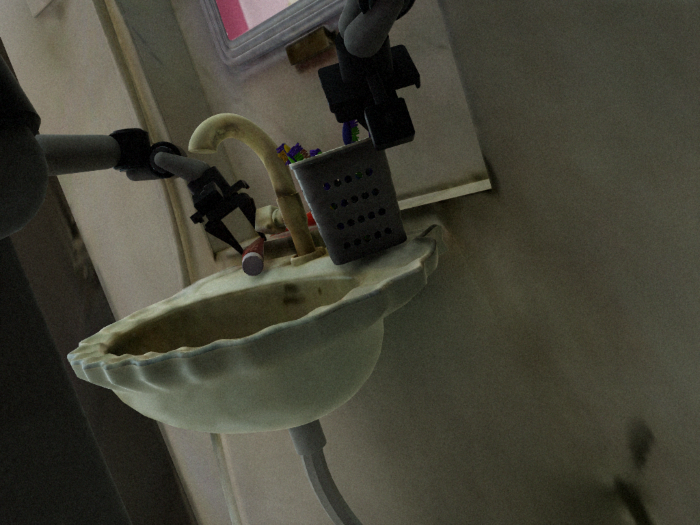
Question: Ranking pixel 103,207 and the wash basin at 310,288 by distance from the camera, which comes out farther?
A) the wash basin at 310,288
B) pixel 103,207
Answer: B) pixel 103,207

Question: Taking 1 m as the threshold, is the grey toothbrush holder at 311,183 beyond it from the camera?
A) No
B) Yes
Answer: A) No

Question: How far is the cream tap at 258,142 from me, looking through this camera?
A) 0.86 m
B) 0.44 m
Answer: A) 0.86 m

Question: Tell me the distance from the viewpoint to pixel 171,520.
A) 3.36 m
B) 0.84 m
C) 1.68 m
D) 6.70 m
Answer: C) 1.68 m

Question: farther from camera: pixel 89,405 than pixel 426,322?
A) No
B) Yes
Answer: B) Yes

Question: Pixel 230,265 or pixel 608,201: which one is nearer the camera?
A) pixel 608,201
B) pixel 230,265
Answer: A) pixel 608,201

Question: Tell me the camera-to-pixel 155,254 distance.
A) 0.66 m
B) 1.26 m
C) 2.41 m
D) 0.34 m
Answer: B) 1.26 m

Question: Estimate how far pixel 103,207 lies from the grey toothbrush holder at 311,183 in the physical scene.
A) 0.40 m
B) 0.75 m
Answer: B) 0.75 m

